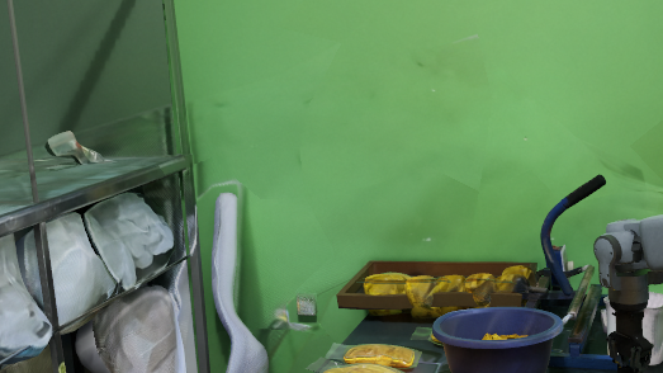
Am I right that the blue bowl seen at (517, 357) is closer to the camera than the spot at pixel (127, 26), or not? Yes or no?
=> yes
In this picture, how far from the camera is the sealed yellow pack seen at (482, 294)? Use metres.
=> 2.30
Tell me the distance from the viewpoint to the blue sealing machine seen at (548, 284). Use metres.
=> 2.42
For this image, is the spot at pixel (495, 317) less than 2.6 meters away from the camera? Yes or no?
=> yes
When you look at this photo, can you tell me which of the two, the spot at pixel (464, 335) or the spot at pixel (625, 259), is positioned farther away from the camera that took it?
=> spot at pixel (464, 335)
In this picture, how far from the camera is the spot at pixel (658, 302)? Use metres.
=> 2.10
